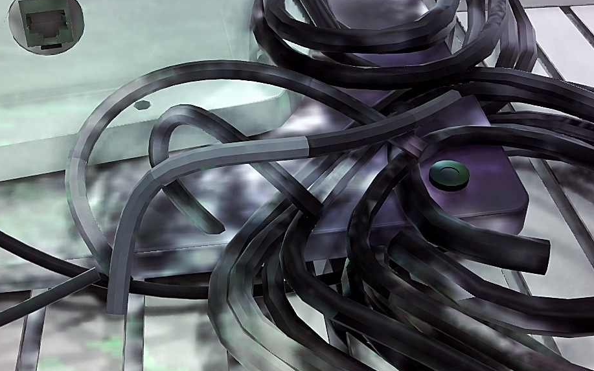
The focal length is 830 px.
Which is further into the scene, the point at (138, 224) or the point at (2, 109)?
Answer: the point at (2, 109)
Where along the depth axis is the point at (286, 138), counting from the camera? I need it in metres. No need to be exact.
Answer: 0.22 meters
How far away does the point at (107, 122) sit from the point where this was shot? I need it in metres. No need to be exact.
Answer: 0.25 meters
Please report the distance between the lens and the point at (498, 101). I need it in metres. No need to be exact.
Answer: 0.32 meters
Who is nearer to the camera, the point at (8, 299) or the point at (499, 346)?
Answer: the point at (499, 346)
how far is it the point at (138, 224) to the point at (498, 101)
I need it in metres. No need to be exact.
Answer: 0.16 meters
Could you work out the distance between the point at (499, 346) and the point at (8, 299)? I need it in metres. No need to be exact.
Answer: 0.15 meters
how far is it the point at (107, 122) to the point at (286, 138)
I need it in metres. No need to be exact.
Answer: 0.06 meters
